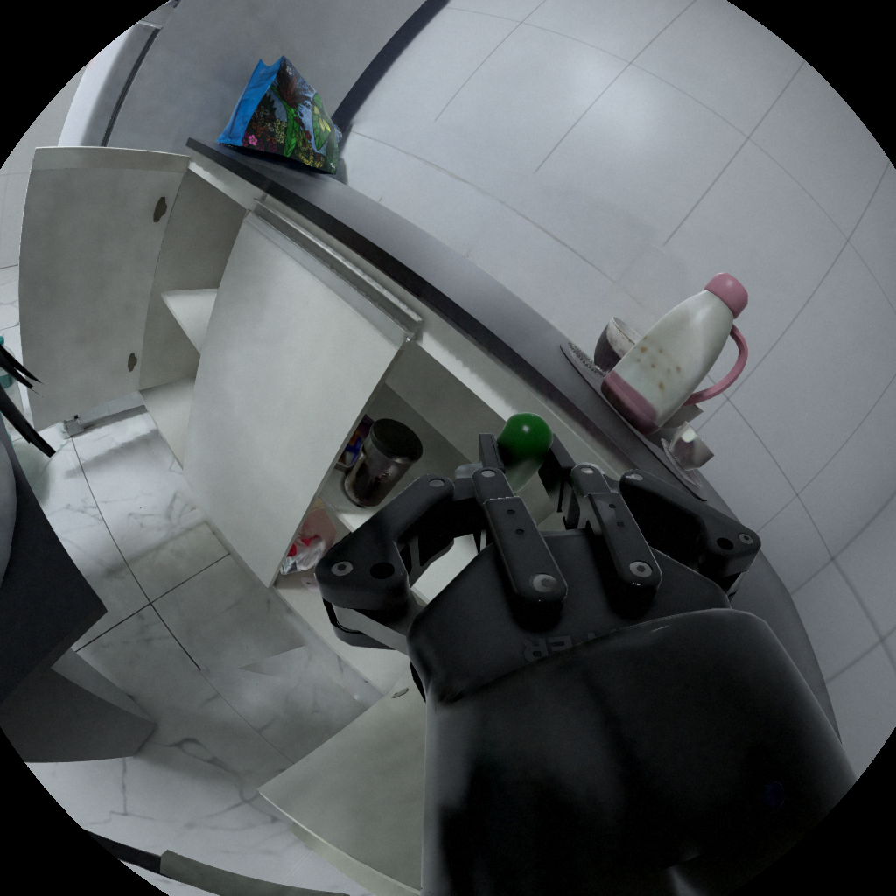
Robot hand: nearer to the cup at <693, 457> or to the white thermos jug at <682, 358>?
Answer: The white thermos jug.
